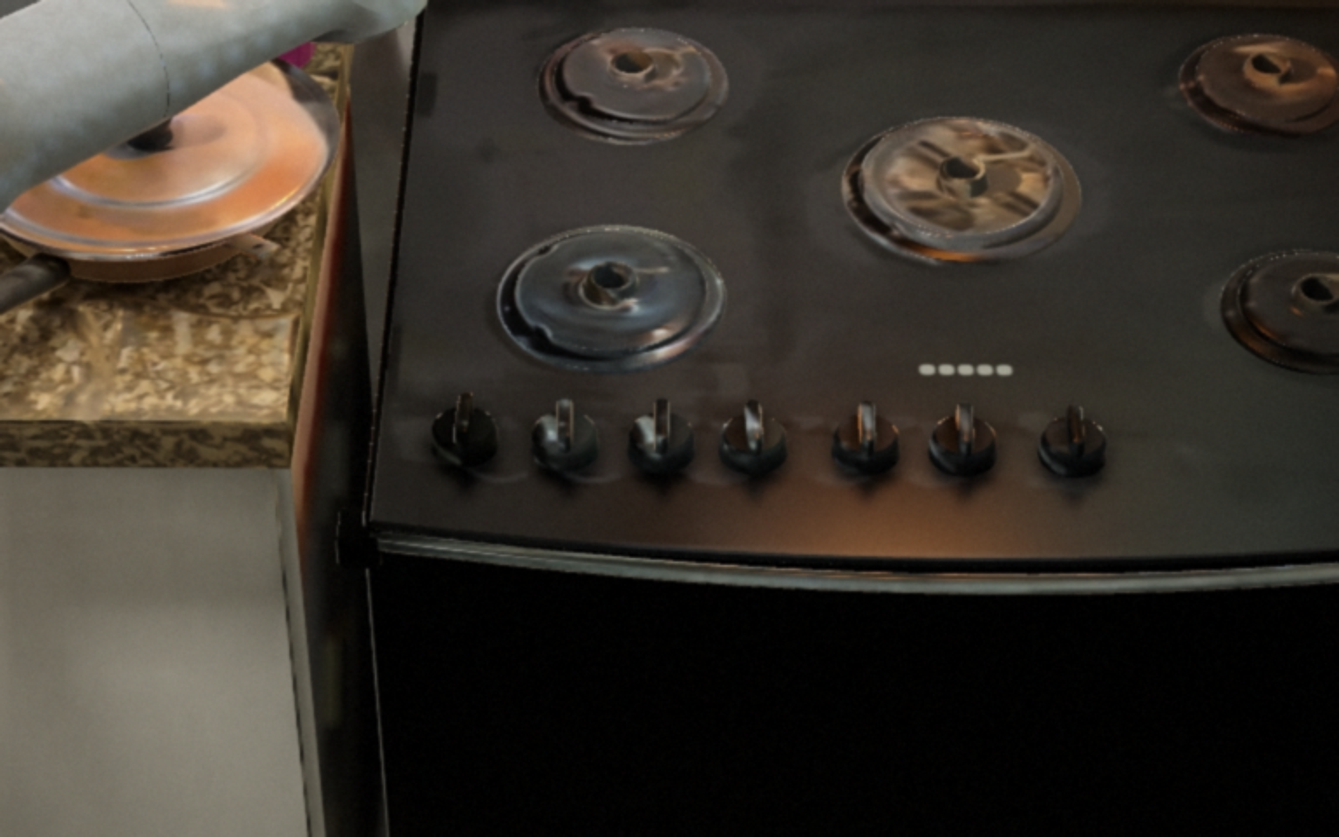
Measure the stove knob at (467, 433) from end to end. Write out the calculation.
Physical span ≈ 4.4 cm
Endpoints: (439, 460), (488, 415)
Span in pixels = sqrt((488 - 439)^2 + (460 - 415)^2) = 67 px
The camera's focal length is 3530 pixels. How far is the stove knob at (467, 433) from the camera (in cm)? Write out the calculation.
Depth = focal length * physical span / span in pixels = 3530 * 4.4 / 67 = 231.8 cm
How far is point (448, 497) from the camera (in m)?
2.294
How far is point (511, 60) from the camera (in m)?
2.651
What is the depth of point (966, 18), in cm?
269.2
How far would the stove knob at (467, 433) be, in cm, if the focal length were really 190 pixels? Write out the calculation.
Depth = focal length * physical span / span in pixels = 190 * 4.4 / 67 = 12.5 cm
